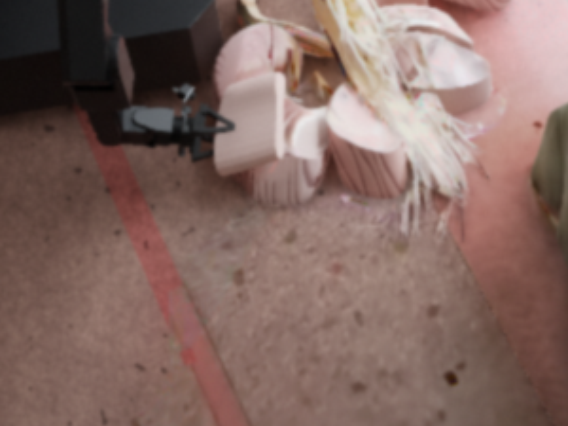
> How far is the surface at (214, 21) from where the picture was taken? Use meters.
approximately 2.86 m
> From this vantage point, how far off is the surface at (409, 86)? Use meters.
approximately 2.80 m
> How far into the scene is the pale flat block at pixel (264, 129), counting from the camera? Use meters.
approximately 2.75 m
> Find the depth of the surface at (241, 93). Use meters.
approximately 2.80 m
